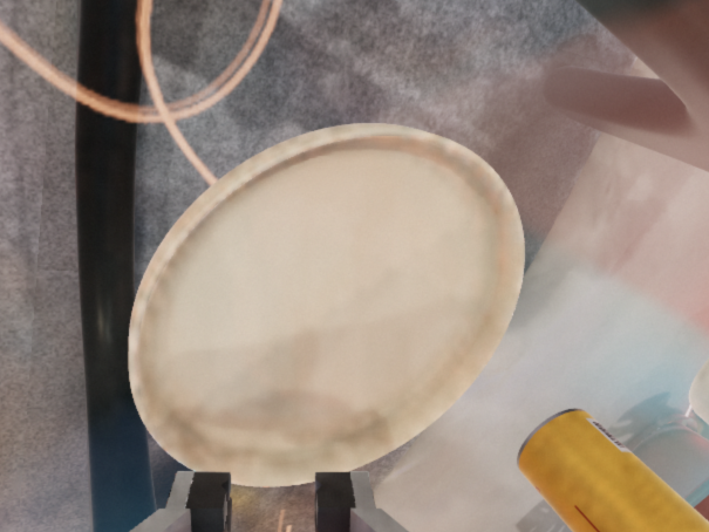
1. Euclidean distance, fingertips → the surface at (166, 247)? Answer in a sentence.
Distance from the claw tips to the surface at (166, 247) is estimated at 96 mm.
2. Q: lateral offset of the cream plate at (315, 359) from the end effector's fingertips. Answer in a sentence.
To line the gripper up with the cream plate, it needs to move 17 mm right.
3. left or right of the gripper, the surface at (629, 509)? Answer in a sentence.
Relative to the end effector, the surface at (629, 509) falls on the right.
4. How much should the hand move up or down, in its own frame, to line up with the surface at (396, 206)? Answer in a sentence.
The gripper's vertical error to the surface at (396, 206), expressed in its own frame, is 59 mm up.
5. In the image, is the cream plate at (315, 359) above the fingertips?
Yes.
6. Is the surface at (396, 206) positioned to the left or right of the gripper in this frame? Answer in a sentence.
From the hand's current position, the surface at (396, 206) is to the right.
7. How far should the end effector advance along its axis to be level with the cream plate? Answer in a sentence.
The forward distance from the fingertips along the tool axis to the cream plate is 129 mm.
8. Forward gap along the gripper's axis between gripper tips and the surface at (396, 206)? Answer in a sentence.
Along where the gripper points, the separation between its tips and the surface at (396, 206) is 122 mm.
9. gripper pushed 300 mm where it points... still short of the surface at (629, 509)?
no
